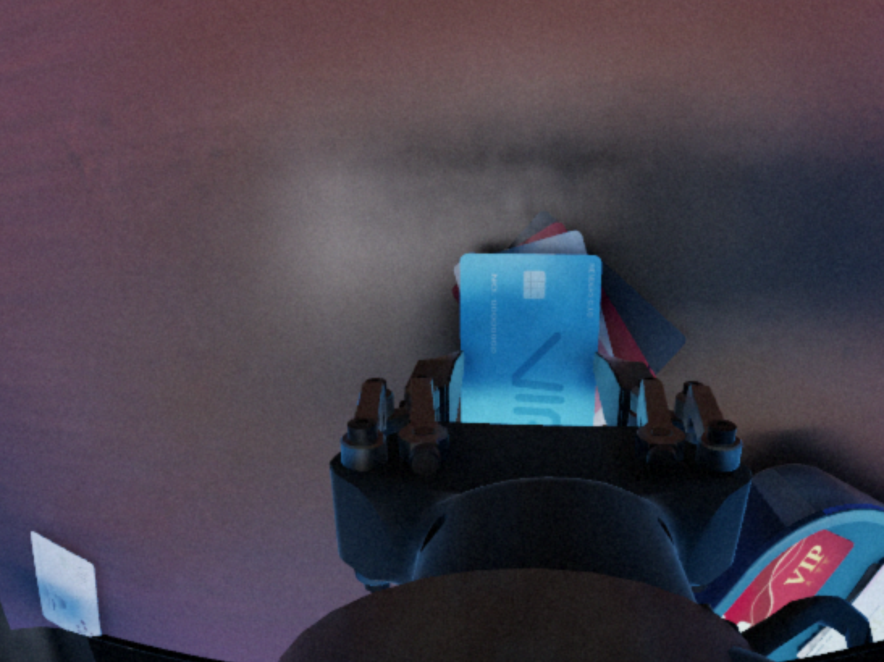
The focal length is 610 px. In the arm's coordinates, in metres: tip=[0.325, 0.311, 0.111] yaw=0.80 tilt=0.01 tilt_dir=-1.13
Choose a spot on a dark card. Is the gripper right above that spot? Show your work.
Dark card: at (658, 349)
Where the gripper would land: (528, 348)
Error right in the image ≈ 0.057 m
Error up in the image ≈ -0.001 m
Image right, in the arm's axes = (cos(yaw), sin(yaw)) = (cos(0.80), sin(0.80)) = (0.697, 0.717)
Image up, in the arm's axes = (-sin(yaw), cos(yaw)) = (-0.717, 0.697)
Move = error right × image right + error up × image up = 0.057 × (0.697, 0.717) + (-0.001) × (-0.717, 0.697) = (0.040, 0.040) m
Goal = tip + move = (0.325, 0.311) + (0.040, 0.040) = (0.365, 0.351) m
Distance to move = √(0.040² + 0.040²) = 0.057 m
Lined up (within 0.02 m)? 0.057 ≥ 0.02, so no
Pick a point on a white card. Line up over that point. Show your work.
White card: at (81, 612)
Where the gripper would land: (528, 348)
Error right in the image ≈ -0.294 m
Error up in the image ≈ -0.202 m
Image right, in the arm's axes = (cos(yaw), sin(yaw)) = (cos(0.80), sin(0.80)) = (0.697, 0.717)
Image up, in the arm's axes = (-sin(yaw), cos(yaw)) = (-0.717, 0.697)
Move = error right × image right + error up × image up = -0.294 × (0.697, 0.717) + (-0.202) × (-0.717, 0.697) = (-0.060, -0.352) m
Goal = tip + move = (0.325, 0.311) + (-0.060, -0.352) = (0.265, -0.041) m
Distance to move = √((-0.060)² + (-0.352)²) = 0.357 m
Lined up already (within 0.02 m)? 0.357 ≥ 0.02, so no
